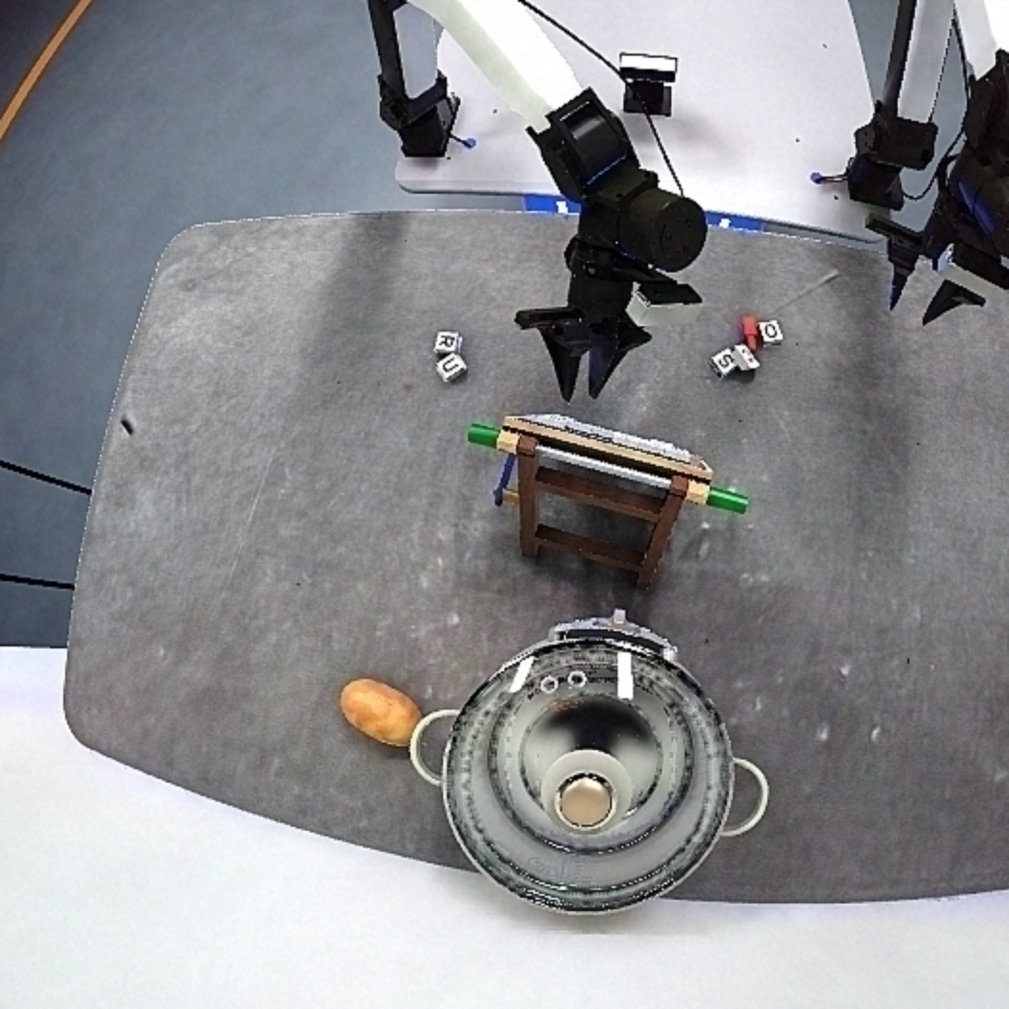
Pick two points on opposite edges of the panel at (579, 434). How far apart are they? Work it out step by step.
True span ≈ 17.2 cm
Opposite edges: (508, 416), (711, 470)
Span in pixels = sqrt((711 - 508)^2 + (470 - 416)^2) = 210 px
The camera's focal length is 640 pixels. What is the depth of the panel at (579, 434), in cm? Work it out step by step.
Depth = focal length * true span / span in pixels = 640 * 17.2 / 210 = 52.4 cm
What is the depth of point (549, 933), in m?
0.478
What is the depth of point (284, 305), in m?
0.765
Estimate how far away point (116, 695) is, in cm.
69.3
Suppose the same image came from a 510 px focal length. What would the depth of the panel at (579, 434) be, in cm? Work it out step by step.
Depth = focal length * true span / span in pixels = 510 * 17.2 / 210 = 41.8 cm
